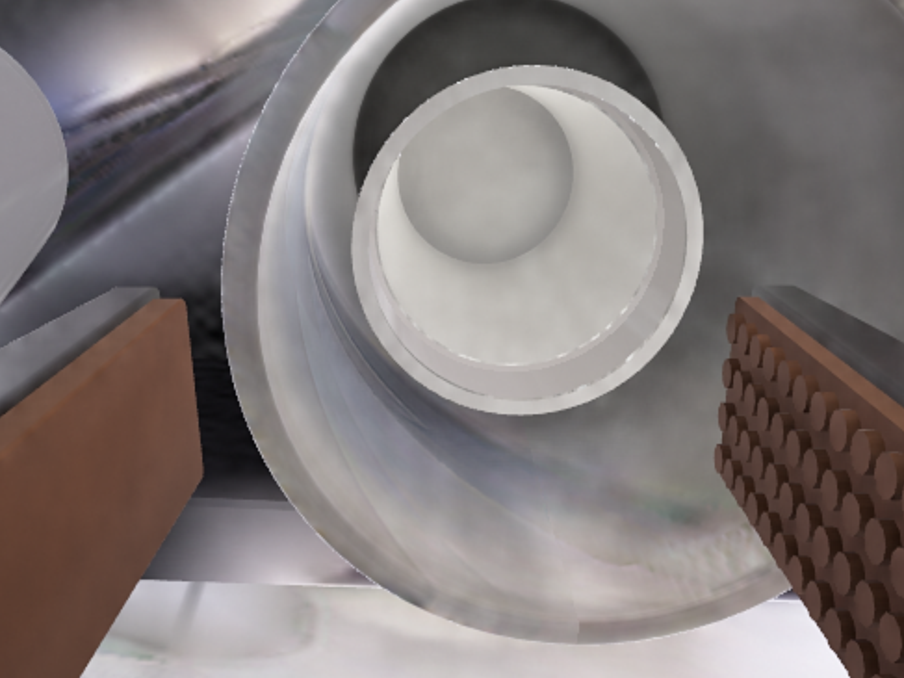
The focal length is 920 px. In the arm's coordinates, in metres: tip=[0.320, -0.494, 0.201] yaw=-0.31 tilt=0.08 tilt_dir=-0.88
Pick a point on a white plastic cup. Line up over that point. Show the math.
White plastic cup: pixel (533, 246)
Where the gripper would land: (415, 156)
Offset right in the picture ≈ 0.036 m
Offset up in the picture ≈ -0.027 m
Picture right, in the arm's axes = (cos(yaw), sin(yaw)) = (cos(-0.31), sin(-0.31)) = (0.952, -0.305)
Picture up, in the arm's axes = (-sin(yaw), cos(yaw)) = (0.305, 0.952)
Move = offset right * picture right + offset up * picture up = 0.036 * (0.952, -0.305) + (-0.027) * (0.305, 0.952) = (0.026, -0.037) m
Goal = tip + move = (0.320, -0.494) + (0.026, -0.037) = (0.346, -0.531) m
Length of the move = sqrt(0.026^2 + (-0.037)^2) = 0.045 m
Lined up before the move (within 0.02 m)? 0.045 >= 0.02, so no
